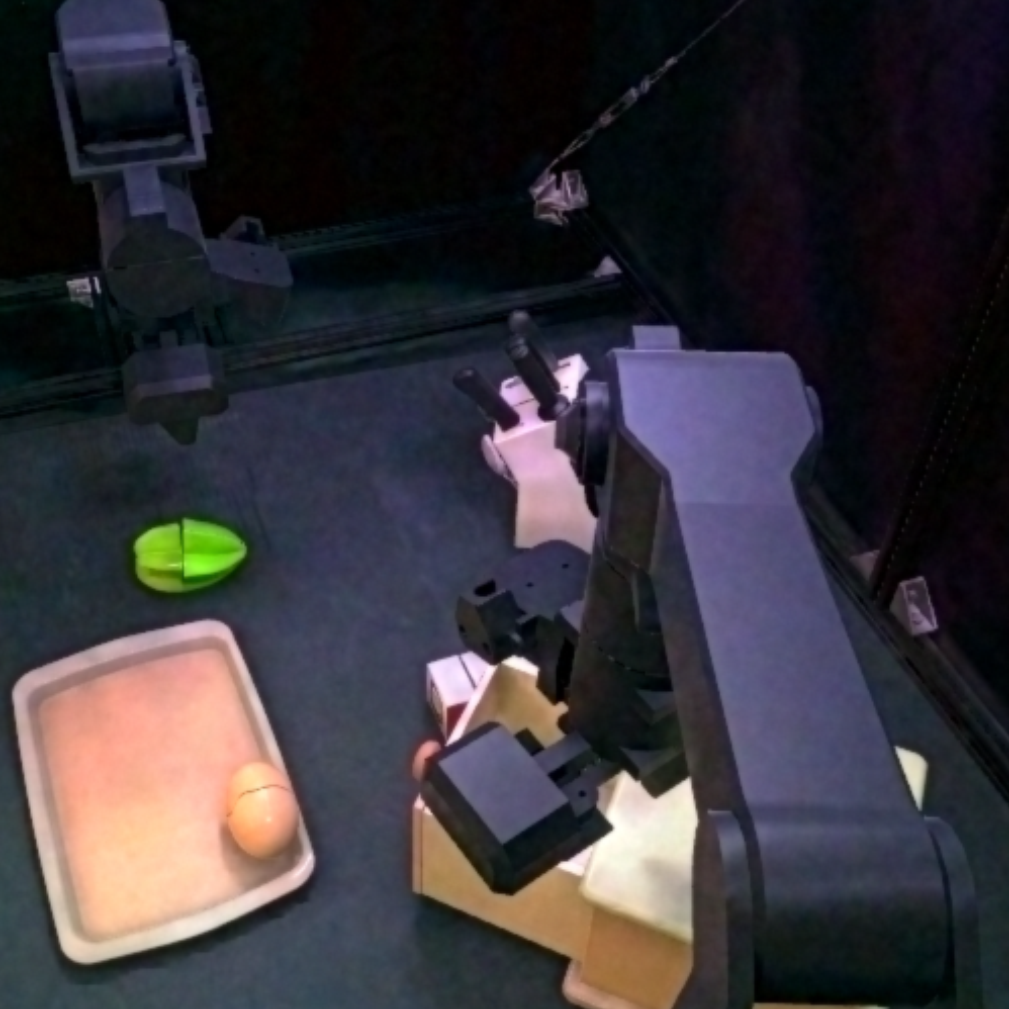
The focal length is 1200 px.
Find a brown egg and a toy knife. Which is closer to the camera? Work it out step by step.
Brown egg: at (271, 834), depth: about 69.7 cm
Toy knife: at (504, 411), depth: about 83.4 cm
Compare the depths: 69.7 < 83.4
Closer to the camera: brown egg
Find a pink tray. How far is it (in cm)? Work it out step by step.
Position in the image: (124, 864)
Opposite edges: (32, 826), (278, 749)
Size in the image = sqrt((278 - 32)^2 + (826 - 749)^2) = 258 px
Actual size: about 15.3 cm
Distance = focal length * actual size / size in the image = 1200 * 15.3 / 258 = 71.2 cm
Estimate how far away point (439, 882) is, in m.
0.679
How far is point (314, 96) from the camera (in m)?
1.123
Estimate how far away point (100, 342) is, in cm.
110.1
